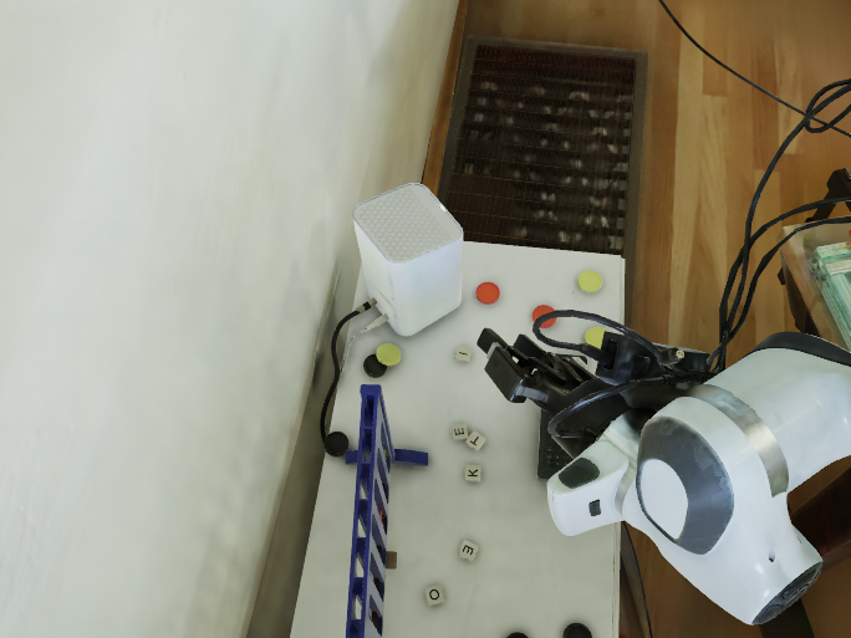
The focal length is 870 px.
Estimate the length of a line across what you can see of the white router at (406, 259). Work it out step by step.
Physical size ~ 12.7 cm
Edges: (362, 261), (462, 257)
Apparent size = sqrt((462 - 362)**2 + (261 - 257)**2) = 100 px
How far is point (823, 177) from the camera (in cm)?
195.8
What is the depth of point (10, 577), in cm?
49.8
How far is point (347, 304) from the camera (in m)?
1.370
